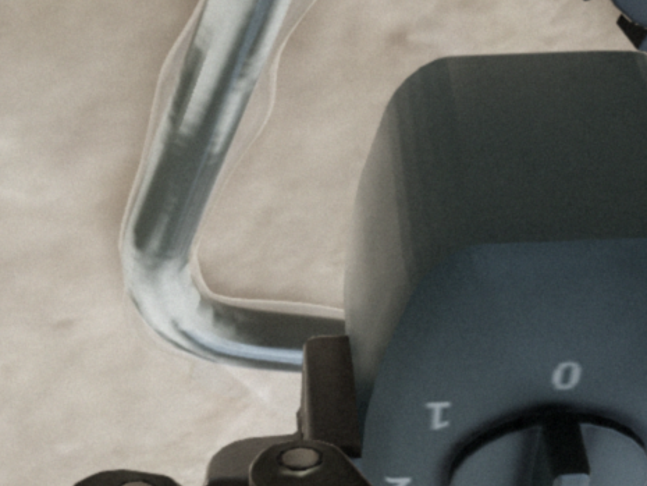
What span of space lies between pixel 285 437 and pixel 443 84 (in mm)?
50

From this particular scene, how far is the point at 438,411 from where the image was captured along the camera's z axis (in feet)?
0.458

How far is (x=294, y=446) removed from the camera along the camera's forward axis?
0.124 m

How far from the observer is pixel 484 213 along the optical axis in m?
0.122

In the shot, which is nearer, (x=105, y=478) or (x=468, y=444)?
(x=105, y=478)

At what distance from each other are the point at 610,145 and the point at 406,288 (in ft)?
0.100

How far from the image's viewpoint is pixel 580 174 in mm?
126

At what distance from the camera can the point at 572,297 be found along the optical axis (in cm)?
12.5

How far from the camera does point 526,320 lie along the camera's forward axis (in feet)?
0.419

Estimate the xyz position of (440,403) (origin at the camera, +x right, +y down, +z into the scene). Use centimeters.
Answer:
(1.5, 2.1, 13.8)

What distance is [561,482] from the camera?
13.4 centimetres

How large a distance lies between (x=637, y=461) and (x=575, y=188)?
43mm

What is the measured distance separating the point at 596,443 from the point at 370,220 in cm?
4.2

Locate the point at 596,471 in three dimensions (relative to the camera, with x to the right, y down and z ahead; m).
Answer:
(0.037, 0.031, 0.146)

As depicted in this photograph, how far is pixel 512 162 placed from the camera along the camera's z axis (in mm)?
128
